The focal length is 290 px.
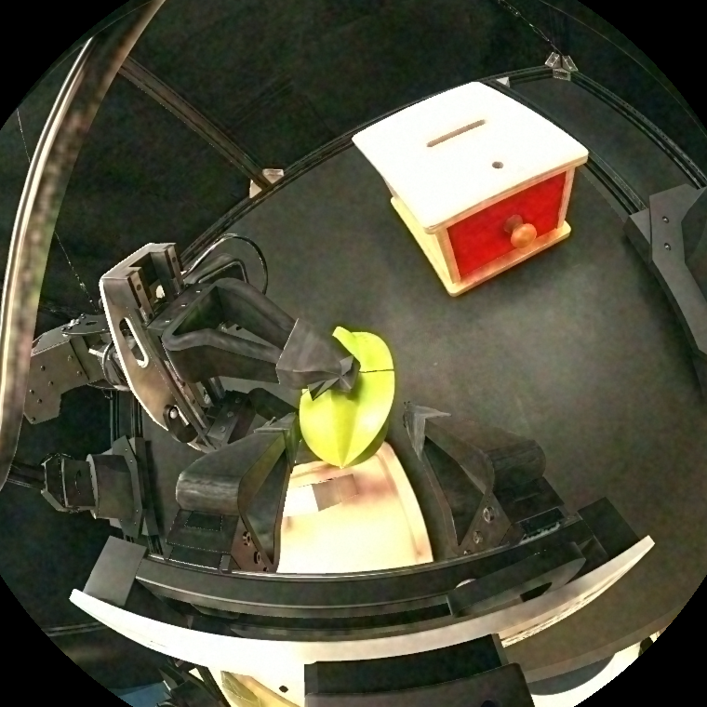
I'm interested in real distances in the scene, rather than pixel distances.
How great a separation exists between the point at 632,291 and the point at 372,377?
0.265 m

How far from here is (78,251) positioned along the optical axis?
36.9cm

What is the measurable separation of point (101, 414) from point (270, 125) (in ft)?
2.433

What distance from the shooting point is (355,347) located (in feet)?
0.477

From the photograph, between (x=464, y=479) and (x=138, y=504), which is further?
(x=138, y=504)

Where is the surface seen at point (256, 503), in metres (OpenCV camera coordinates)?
(-0.038, 0.059, 0.098)

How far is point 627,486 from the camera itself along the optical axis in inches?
5.69

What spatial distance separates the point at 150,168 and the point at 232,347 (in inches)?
17.94

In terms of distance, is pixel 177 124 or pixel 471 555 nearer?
pixel 471 555

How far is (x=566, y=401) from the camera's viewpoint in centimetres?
19.1

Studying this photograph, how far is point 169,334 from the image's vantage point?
9.7 centimetres

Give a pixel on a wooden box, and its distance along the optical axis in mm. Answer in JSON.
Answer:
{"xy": [454, 193], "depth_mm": 158}

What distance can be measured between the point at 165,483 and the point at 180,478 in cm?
47.4

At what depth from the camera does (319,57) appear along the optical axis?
9.39 inches

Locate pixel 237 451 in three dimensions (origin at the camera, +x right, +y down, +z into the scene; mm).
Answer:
(-39, 33, 87)

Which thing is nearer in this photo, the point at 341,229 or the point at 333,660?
the point at 333,660

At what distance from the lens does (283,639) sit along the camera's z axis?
0.236 metres

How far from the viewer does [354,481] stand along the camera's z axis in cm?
25.1
